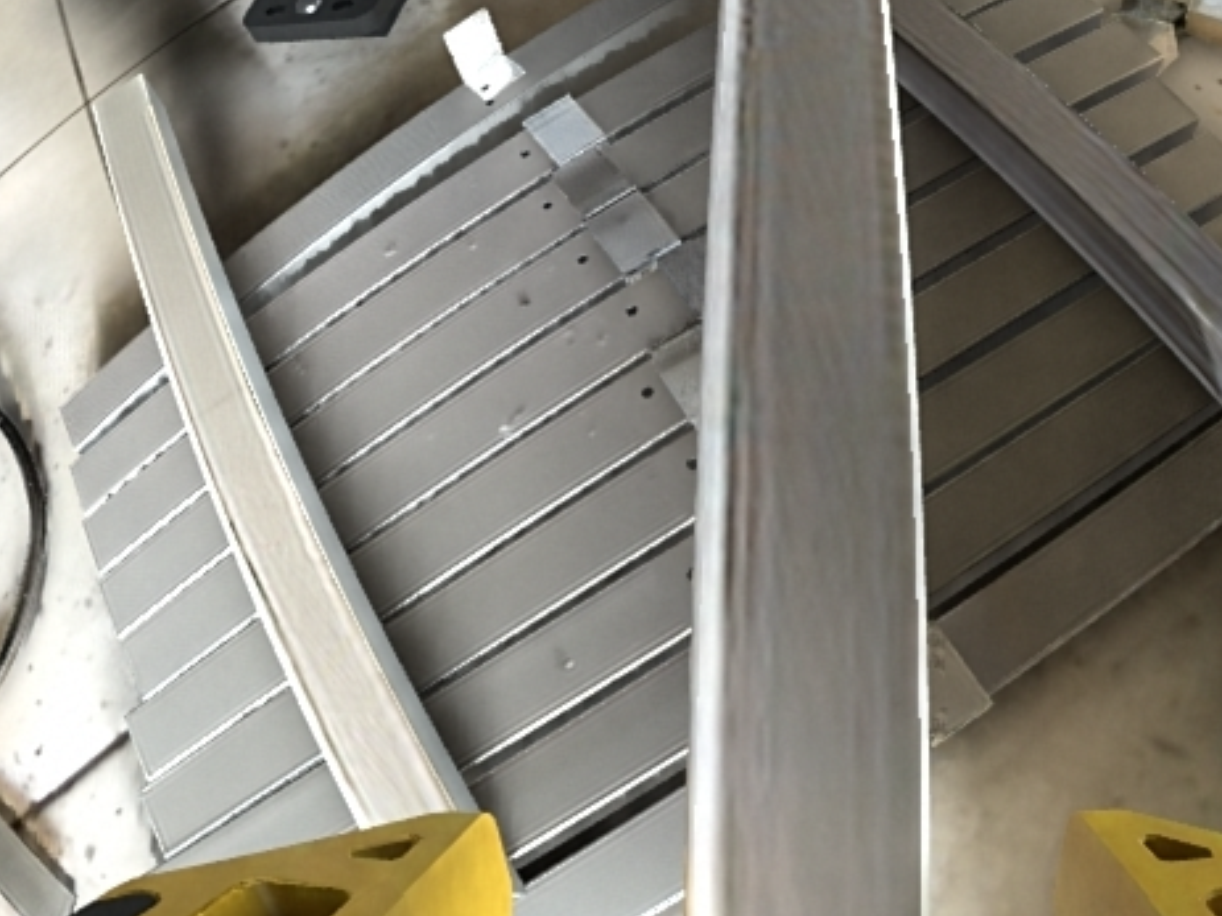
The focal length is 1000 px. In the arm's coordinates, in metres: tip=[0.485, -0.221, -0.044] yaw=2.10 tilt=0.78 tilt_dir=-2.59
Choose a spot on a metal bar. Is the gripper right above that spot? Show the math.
Metal bar: pixel (1120, 413)
Where the gripper would land: (783, 857)
Offset right in the picture ≈ 0.088 m
Offset up in the picture ≈ 0.115 m
Picture right, in the arm's axes = (cos(yaw), sin(yaw)) = (cos(2.10), sin(2.10)) = (-0.505, 0.863)
Picture up, in the arm's axes = (-sin(yaw), cos(yaw)) = (-0.863, -0.505)
Move = offset right · picture right + offset up · picture up = 0.088 · (-0.505, 0.863) + 0.115 · (-0.863, -0.505) = (-0.144, 0.018) m
Target = tip + move = (0.485, -0.221) + (-0.144, 0.018) = (0.341, -0.203) m
Distance to move = √((-0.144)² + 0.018²) = 0.145 m
Lined up (within 0.02 m)? 0.145 ≥ 0.02, so no
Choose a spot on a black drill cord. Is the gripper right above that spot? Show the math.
Black drill cord: pixel (9, 645)
Where the gripper would land: (783, 857)
Offset right in the picture ≈ -0.279 m
Offset up in the picture ≈ 0.051 m
Picture right, in the arm's axes = (cos(yaw), sin(yaw)) = (cos(2.10), sin(2.10)) = (-0.505, 0.863)
Picture up, in the arm's axes = (-sin(yaw), cos(yaw)) = (-0.863, -0.505)
Move = offset right · picture right + offset up · picture up = -0.279 · (-0.505, 0.863) + 0.051 · (-0.863, -0.505) = (0.097, -0.267) m
Target = tip + move = (0.485, -0.221) + (0.097, -0.267) = (0.582, -0.488) m
Distance to move = √(0.097² + (-0.267)²) = 0.284 m
Lined up (within 0.02 m)? 0.284 ≥ 0.02, so no
